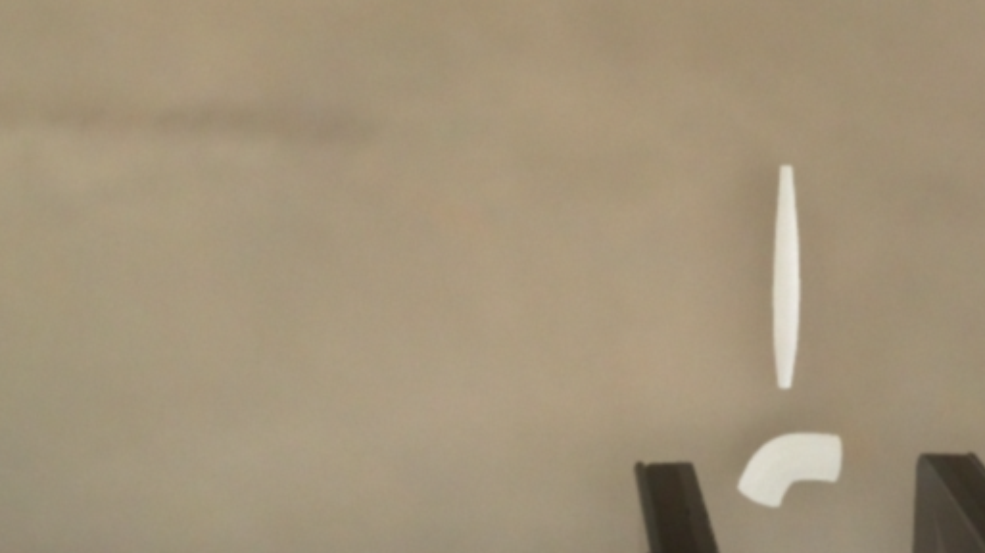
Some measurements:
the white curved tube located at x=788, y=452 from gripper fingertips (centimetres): 1.3
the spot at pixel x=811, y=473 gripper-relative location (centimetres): right 0.3 / up 0.4 / forward 1.0
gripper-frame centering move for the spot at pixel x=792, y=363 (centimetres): right 0.1 / up 1.7
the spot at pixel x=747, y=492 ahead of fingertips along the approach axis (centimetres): 1.1
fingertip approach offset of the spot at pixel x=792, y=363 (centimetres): 1.4
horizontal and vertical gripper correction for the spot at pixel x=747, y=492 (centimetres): left 0.5 / up 0.1
